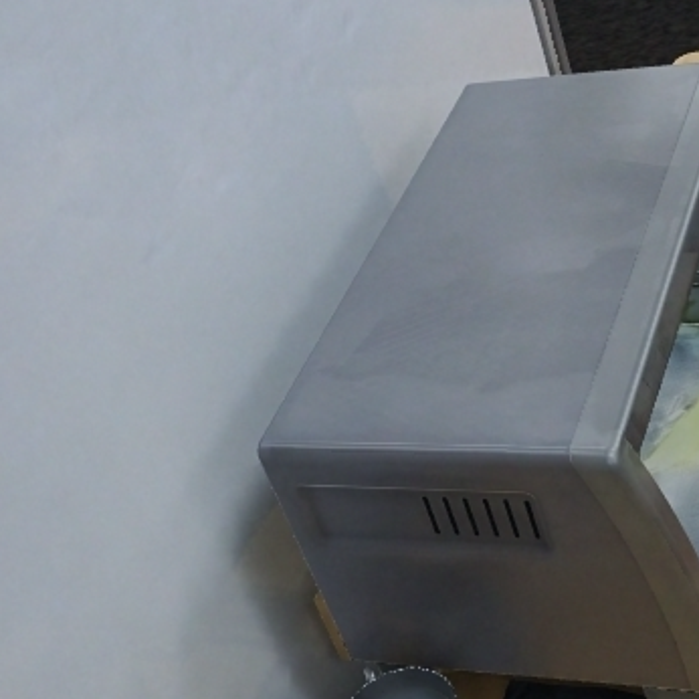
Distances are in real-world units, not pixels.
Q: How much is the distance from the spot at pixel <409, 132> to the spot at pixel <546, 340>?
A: 13 inches
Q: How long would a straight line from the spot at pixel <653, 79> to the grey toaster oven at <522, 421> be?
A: 13 inches
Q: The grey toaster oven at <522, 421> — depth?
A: 28 inches
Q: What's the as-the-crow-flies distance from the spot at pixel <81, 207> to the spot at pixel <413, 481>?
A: 9 inches
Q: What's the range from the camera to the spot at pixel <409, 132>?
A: 41 inches
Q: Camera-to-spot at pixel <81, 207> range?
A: 29 inches
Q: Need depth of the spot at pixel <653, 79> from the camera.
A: 37 inches
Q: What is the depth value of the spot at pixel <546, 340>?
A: 30 inches
